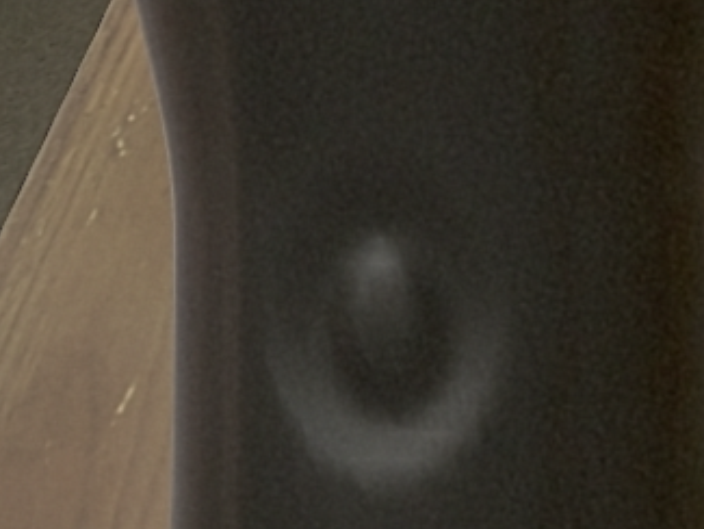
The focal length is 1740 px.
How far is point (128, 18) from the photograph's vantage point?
54.9 cm

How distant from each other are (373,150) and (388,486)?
1.2cm

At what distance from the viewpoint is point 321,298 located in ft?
0.216

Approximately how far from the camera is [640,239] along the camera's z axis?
66mm

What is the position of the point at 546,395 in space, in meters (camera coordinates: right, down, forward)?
(0.007, 0.005, 0.064)

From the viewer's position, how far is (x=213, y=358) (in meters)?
0.069

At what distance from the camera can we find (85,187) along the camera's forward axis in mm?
499

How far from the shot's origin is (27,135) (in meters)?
1.995

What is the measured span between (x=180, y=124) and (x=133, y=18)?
0.488 m

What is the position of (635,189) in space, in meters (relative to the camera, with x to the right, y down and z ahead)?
(0.011, -0.003, 0.066)

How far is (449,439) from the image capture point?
0.210ft

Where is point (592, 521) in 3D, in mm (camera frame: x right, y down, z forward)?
(9, 9, 64)

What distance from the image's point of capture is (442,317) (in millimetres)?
65

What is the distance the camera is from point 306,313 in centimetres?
6.6

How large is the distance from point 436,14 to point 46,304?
418mm
